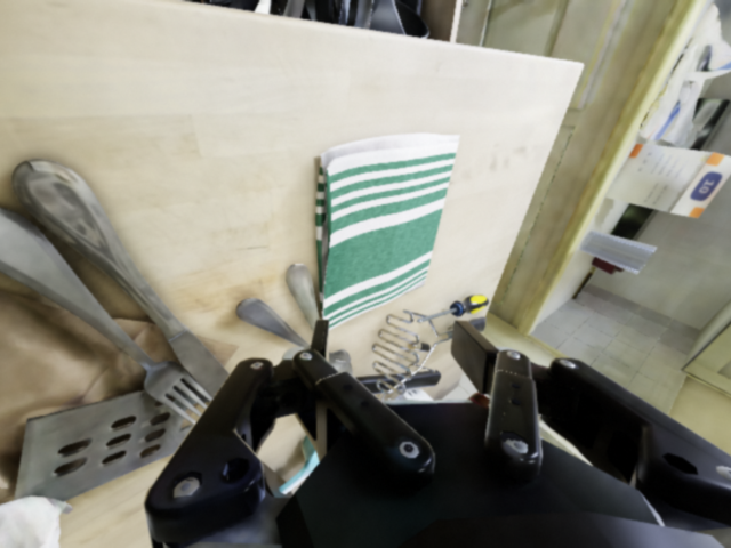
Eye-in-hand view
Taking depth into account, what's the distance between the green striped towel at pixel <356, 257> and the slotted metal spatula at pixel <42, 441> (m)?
about 0.239 m
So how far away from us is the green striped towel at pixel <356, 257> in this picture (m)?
about 0.265 m
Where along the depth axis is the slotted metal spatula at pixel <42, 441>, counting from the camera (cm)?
about 15.8 cm
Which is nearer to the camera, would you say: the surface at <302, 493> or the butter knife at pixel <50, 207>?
the surface at <302, 493>
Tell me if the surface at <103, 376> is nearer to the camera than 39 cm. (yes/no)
yes
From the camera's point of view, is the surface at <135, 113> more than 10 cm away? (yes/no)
yes
